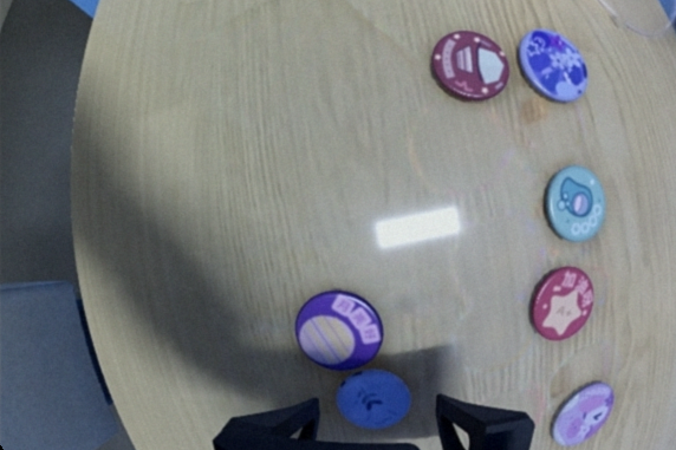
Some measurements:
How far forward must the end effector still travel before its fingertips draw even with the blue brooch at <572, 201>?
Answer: 8 mm
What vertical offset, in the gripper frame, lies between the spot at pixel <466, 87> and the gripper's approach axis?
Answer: up by 188 mm
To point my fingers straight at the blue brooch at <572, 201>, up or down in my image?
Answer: up
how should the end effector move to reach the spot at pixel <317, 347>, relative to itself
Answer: left by 34 mm; up by 36 mm; forward by 7 mm
